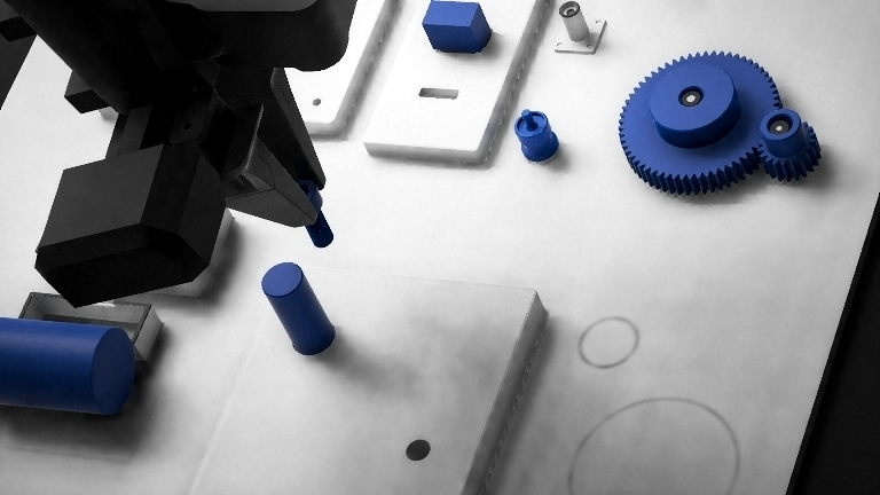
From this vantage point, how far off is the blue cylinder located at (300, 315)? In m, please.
1.24m
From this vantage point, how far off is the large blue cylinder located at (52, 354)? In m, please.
1.27m
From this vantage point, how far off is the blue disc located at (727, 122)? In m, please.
1.26m
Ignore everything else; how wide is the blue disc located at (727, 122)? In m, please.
0.06m
